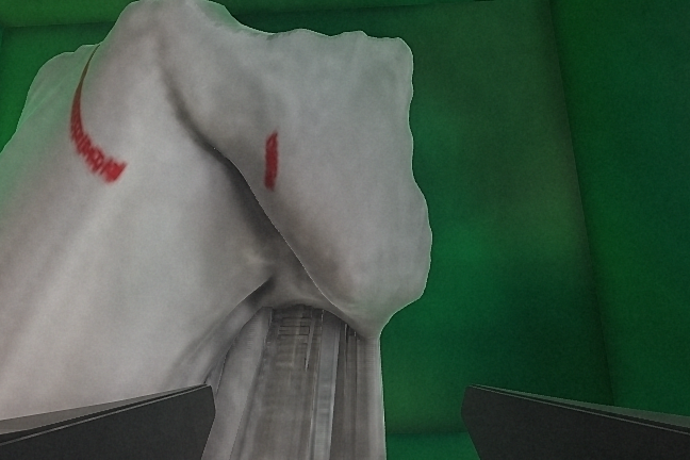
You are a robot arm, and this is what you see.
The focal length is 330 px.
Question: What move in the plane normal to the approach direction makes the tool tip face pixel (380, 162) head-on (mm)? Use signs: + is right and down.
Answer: [+19, -57]

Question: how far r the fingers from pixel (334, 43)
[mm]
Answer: 157

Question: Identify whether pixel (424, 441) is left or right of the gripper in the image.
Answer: right

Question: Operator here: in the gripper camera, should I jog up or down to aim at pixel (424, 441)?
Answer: down

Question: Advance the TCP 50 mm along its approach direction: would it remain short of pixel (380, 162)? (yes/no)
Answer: Yes.

